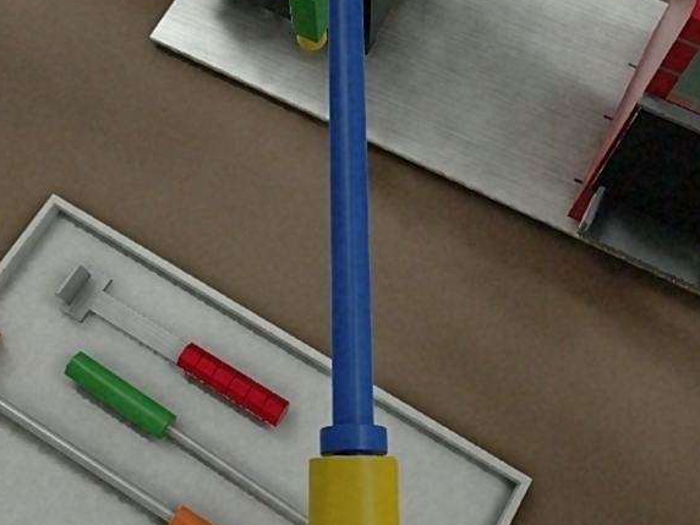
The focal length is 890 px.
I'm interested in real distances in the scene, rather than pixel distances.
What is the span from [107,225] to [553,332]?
25.0cm

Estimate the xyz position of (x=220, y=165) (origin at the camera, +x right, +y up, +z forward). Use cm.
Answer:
(-7.4, 5.6, 50.3)

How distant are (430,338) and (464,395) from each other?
34mm

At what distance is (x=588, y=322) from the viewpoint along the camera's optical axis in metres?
0.47

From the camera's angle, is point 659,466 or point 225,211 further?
point 225,211

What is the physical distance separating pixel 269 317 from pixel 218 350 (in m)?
0.03

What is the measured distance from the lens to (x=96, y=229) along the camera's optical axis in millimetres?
481

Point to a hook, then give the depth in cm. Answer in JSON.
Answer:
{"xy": [149, 415], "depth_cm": 44.1}

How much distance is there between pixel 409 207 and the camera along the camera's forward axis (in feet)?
1.62

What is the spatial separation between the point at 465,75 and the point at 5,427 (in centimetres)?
31.5

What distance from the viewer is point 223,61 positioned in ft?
1.69

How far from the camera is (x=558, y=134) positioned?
0.50m

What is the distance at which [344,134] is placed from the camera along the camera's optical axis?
232 millimetres

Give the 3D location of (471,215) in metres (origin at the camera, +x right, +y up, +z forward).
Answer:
(0.068, 0.026, 0.492)

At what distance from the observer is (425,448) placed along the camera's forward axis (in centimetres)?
44.9

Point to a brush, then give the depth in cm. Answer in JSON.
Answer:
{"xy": [361, 502], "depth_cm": 19.7}

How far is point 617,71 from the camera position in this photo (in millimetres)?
512

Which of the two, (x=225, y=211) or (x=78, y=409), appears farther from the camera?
(x=225, y=211)
